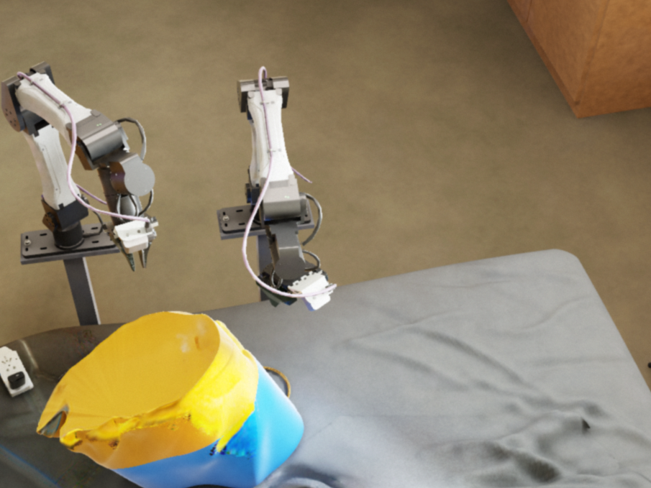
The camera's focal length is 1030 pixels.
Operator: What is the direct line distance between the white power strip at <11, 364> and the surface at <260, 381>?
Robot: About 0.61 m
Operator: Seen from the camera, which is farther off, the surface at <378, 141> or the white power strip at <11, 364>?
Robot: The surface at <378, 141>
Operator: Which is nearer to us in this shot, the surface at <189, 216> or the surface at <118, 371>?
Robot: The surface at <118, 371>
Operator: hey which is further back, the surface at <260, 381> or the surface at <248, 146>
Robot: The surface at <248, 146>
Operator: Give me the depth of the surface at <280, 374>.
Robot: About 2.17 m
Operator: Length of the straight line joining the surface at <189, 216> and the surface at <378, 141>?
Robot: About 0.68 m
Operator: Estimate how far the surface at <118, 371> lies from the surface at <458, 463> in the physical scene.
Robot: About 0.69 m
